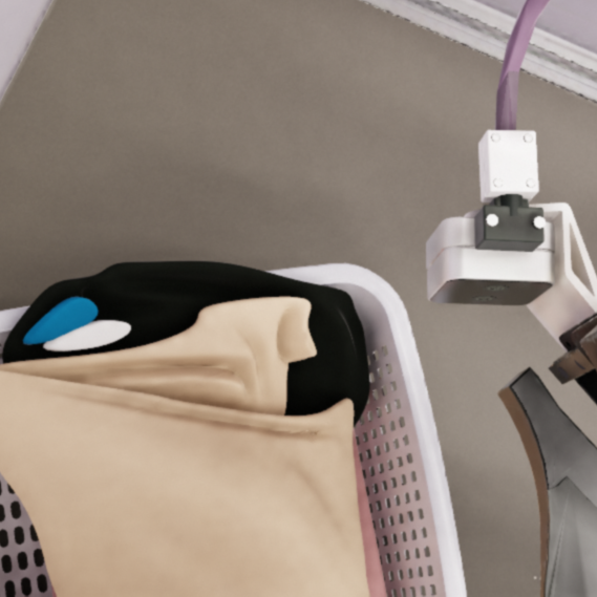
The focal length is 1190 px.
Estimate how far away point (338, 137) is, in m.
0.85
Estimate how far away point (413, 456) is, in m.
0.71
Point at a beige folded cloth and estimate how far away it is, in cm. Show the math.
Position in the image: (221, 514)
Opposite edges: (2, 474), (352, 443)
Size in pixels = √((352 − 2)² + (474 − 443)²) = 351 px
Actual size ≈ 20.1 cm
Depth = focal length × actual size / size in pixels = 1190 × 20.1 / 351 = 68.1 cm
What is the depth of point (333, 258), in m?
0.82
